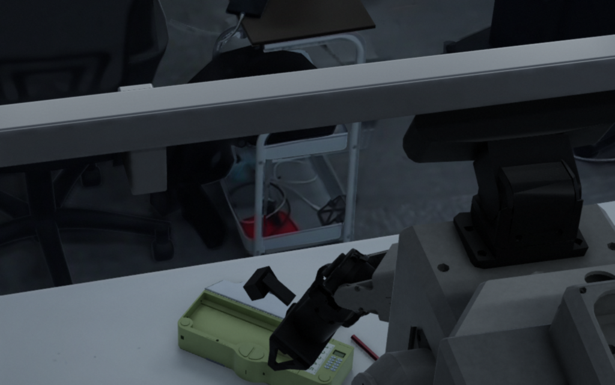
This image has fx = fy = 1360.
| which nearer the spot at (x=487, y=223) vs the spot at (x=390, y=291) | The spot at (x=487, y=223). |
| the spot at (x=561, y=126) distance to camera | 109.1 centimetres. |
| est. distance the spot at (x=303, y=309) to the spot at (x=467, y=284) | 75.1 centimetres. |
